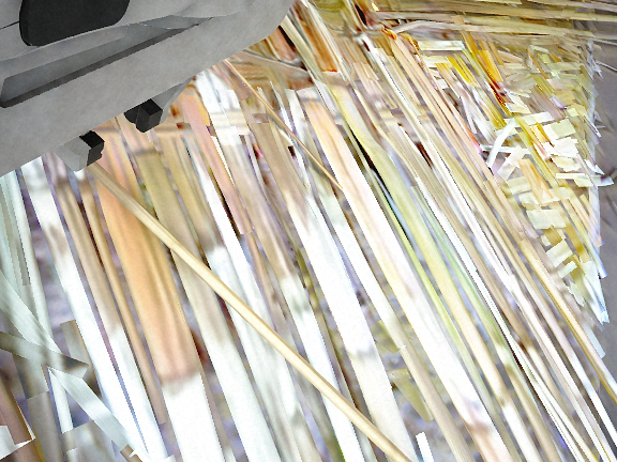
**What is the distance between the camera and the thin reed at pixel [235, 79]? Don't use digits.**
three hundred ninety-nine millimetres

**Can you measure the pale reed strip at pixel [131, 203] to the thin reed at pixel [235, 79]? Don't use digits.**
one hundred forty-eight millimetres

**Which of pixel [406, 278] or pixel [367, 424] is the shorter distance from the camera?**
pixel [367, 424]

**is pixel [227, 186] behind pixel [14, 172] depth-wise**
yes

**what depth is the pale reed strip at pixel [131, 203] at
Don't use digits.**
three hundred two millimetres

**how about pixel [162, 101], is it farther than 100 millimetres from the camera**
yes

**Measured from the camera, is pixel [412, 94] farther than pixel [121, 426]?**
yes

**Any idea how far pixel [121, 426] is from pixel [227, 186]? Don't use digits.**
one hundred sixty millimetres

